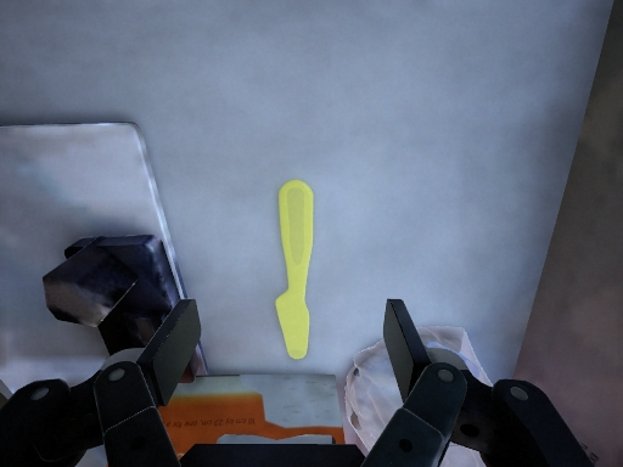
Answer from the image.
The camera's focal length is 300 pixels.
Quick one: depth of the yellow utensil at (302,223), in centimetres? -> Approximately 20.1 cm.
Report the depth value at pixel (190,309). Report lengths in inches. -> Looks like 5.0 in.
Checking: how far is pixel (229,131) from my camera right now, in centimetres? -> The depth is 17.9 cm.
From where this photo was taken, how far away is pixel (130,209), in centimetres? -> Pixel (130,209) sits about 19.7 cm away.
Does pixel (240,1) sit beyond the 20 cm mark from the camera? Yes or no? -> no
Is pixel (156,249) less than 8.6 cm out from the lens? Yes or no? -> no
